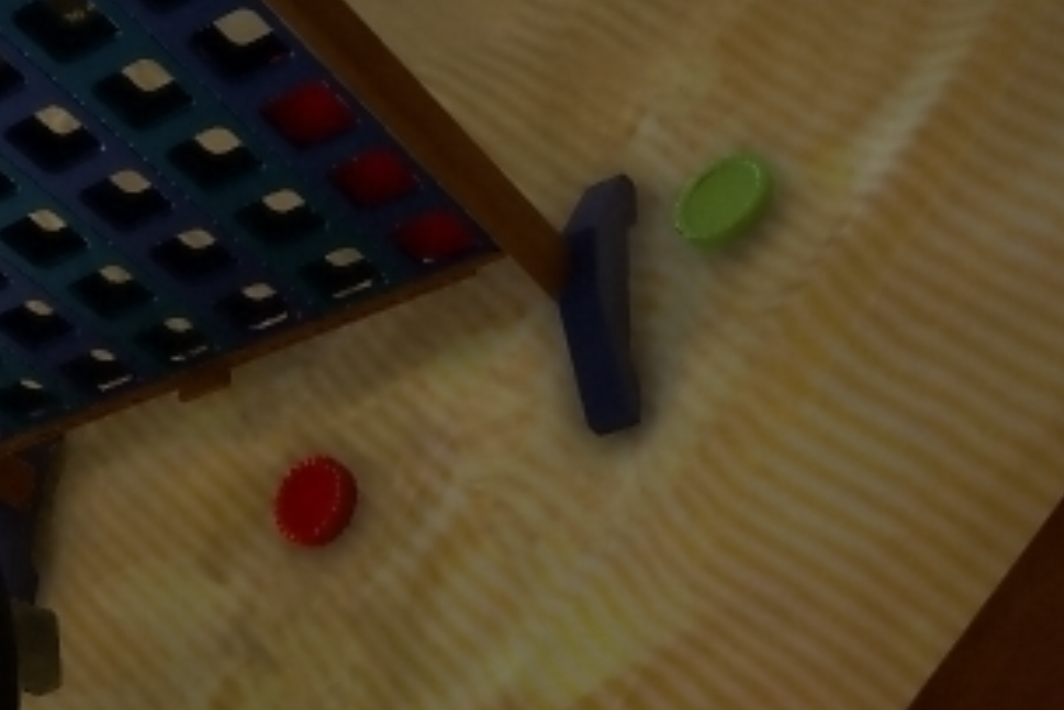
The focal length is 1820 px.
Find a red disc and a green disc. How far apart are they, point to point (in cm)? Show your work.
Red disc: at (313, 515), depth ≈ 62.1 cm
Green disc: at (733, 187), depth ≈ 56.4 cm
Difference across the image ≈ 16.7 cm
Depth difference = 62.1 − 56.4 = 5.7 cm
Distance = √(difference across the image² + depth difference²) = √(16.7² + 5.7²) = 17.6 cm
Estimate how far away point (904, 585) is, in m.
0.468
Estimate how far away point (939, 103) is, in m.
0.523
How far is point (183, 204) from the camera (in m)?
0.554
